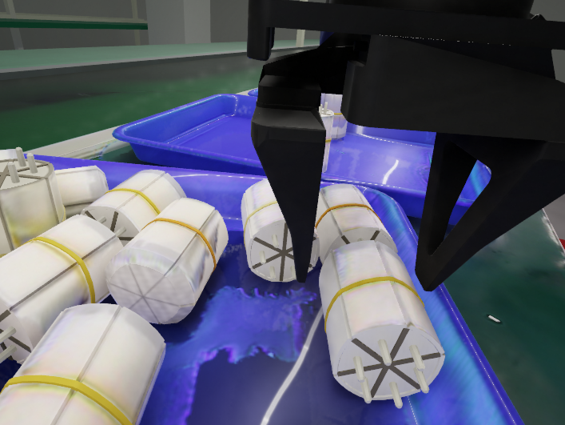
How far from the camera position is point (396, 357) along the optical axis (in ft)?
0.428

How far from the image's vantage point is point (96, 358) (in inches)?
4.05

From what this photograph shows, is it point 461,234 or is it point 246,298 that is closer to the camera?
point 461,234

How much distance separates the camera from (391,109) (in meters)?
0.092

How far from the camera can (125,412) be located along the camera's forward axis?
10.1 centimetres

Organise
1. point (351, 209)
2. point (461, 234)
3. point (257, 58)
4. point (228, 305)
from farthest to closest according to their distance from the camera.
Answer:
point (351, 209) → point (228, 305) → point (461, 234) → point (257, 58)

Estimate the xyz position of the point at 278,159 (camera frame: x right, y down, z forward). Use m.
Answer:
(-0.001, -0.015, 0.100)

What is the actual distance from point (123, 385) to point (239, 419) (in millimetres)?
46

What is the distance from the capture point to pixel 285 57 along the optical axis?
0.138 m

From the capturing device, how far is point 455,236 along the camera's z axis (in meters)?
0.133

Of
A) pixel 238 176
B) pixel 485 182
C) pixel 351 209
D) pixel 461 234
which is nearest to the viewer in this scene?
pixel 461 234

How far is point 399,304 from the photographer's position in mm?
132

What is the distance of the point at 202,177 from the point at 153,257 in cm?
11.9

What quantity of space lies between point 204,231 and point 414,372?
0.353 feet

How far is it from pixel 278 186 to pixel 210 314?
0.293 feet

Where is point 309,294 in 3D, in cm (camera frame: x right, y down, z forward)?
(1.4, 4.3, 19.1)

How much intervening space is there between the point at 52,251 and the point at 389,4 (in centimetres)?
14.7

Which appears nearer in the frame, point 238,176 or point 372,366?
point 372,366

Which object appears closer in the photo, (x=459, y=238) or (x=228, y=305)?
(x=459, y=238)

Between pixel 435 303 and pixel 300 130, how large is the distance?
0.358 feet

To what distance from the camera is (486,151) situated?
12.1 cm

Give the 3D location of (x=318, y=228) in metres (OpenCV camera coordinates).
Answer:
(0.020, 0.009, 0.204)

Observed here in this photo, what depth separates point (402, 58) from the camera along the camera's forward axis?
0.282 feet
